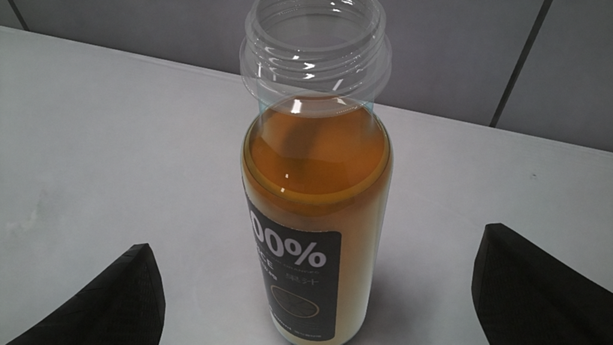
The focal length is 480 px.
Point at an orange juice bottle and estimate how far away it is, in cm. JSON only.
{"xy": [316, 260], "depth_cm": 17.0}
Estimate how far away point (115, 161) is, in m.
0.333
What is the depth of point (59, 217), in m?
0.306
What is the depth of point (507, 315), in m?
0.103
